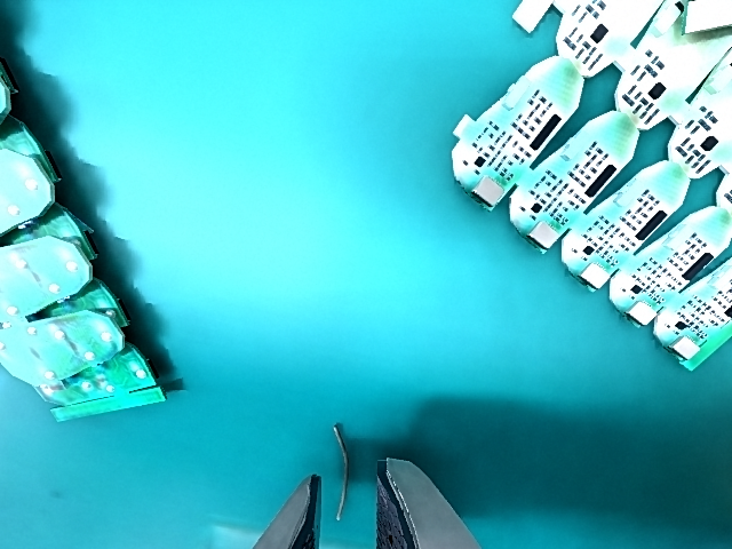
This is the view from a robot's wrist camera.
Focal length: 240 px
How much distance separates the camera from the spot at pixel (150, 391)? Reply in plain English. -> The z-distance from the camera to the spot at pixel (150, 391) is 7.7 cm.
Looking at this photo, what's the depth of the green circuit board panel at (76, 333)? Reply in plain English. -> The green circuit board panel at (76, 333) has a depth from the camera of 6.8 cm.
the depth at the spot at pixel (95, 323)? Reply in plain English. -> The distance between the lens and the spot at pixel (95, 323) is 6.7 cm.
the spot at pixel (201, 36) further than 10 cm from cam
(Y/N) -> N
